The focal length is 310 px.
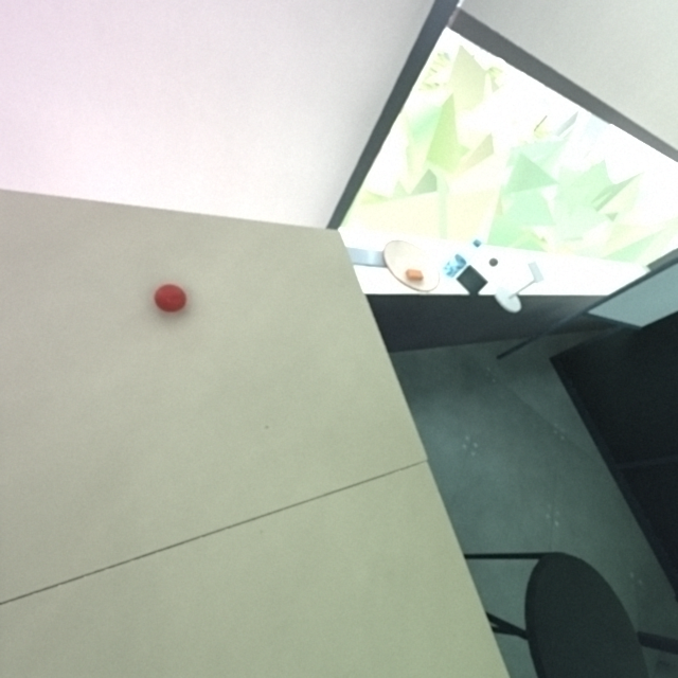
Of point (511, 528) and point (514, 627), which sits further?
point (511, 528)

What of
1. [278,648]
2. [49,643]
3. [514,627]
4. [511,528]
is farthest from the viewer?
[511,528]

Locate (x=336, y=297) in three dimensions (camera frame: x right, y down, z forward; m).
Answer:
(-0.004, -0.064, 0.469)

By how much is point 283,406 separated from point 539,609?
30.86 inches

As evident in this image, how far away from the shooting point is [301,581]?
27.8 centimetres

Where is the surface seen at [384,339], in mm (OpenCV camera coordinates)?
(194, 2, 1326)

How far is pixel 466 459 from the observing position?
54.31 inches

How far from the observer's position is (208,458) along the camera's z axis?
29.6 cm

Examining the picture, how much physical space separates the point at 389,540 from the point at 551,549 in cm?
148.9

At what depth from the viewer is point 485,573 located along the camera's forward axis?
1.156 meters

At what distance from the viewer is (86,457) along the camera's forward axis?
261mm

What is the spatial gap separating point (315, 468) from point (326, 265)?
0.306 m

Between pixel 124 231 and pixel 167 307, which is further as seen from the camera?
pixel 124 231

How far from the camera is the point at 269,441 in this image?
1.071 feet

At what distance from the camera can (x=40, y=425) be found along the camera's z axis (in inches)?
10.22

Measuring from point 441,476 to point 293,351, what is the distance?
3.806 feet

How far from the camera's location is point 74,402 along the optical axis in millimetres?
277
